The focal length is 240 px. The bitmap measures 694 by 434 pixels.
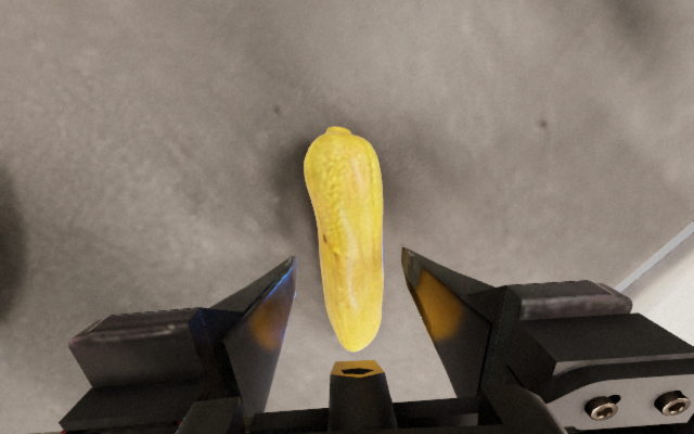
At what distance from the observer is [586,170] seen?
0.503 ft

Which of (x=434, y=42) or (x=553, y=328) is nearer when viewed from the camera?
(x=553, y=328)

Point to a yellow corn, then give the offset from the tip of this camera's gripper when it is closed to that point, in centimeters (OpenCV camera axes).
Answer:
(329, 174), offset (-0.9, -4.5, -2.7)

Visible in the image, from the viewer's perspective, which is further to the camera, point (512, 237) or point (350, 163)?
point (512, 237)

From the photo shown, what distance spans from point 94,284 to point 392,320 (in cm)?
20.2

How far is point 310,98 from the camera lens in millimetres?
140

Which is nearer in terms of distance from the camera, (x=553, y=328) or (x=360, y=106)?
(x=553, y=328)

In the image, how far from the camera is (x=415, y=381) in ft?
0.589

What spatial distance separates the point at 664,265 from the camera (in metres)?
0.184

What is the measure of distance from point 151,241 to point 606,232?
0.303 m

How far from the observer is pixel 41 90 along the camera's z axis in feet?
0.443

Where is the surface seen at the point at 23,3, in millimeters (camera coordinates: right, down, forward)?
(-173, -114, 127)

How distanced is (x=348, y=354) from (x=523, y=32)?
233mm

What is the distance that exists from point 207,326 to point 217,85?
0.135 meters

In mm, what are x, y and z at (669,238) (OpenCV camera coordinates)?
(223, 15, 164)

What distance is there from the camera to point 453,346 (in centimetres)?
8.6

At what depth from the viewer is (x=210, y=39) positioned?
0.133 m

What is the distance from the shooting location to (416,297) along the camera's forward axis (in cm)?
11.6
